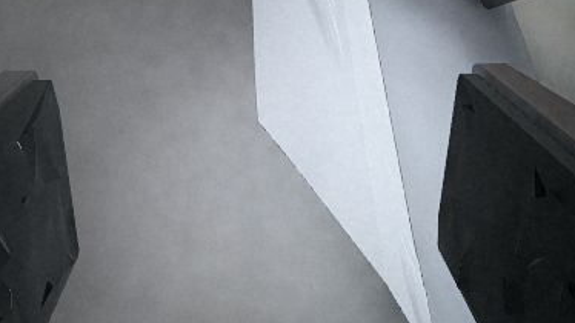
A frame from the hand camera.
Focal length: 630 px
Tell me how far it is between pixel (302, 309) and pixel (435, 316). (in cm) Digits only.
4.0

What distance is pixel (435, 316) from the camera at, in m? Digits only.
0.162

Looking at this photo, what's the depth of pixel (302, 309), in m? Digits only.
0.143

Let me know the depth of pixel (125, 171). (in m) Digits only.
0.135

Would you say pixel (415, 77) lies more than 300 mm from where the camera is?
no

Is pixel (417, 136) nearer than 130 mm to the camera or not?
no

